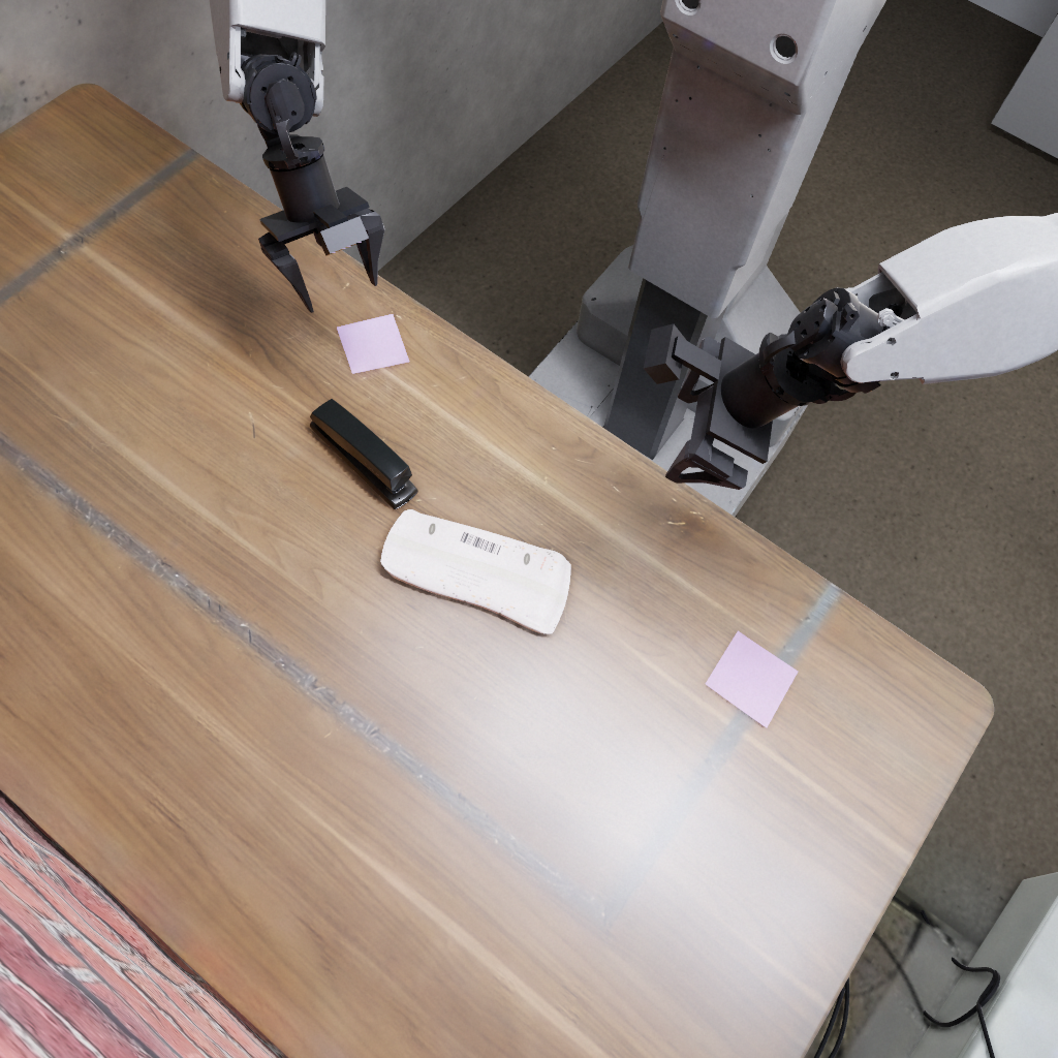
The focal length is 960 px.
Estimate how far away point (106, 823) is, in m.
0.951
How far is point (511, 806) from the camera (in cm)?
98.7
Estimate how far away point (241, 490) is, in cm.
112.4
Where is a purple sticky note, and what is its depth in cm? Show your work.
Position in the image: (383, 334)
Edge pixels: (344, 351), (400, 337)
Size in the image = √((400 - 344)² + (351 - 337)²) = 58 px
Actual size ≈ 7.4 cm
Distance = focal length × actual size / size in the image = 960 × 7.4 / 58 = 122.5 cm
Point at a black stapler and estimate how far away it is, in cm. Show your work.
Position in the image: (364, 444)
Edge pixels: (319, 406), (413, 498)
Size in the image = √((413 - 319)² + (498 - 406)²) = 132 px
Actual size ≈ 15.6 cm
Distance = focal length × actual size / size in the image = 960 × 15.6 / 132 = 113.5 cm
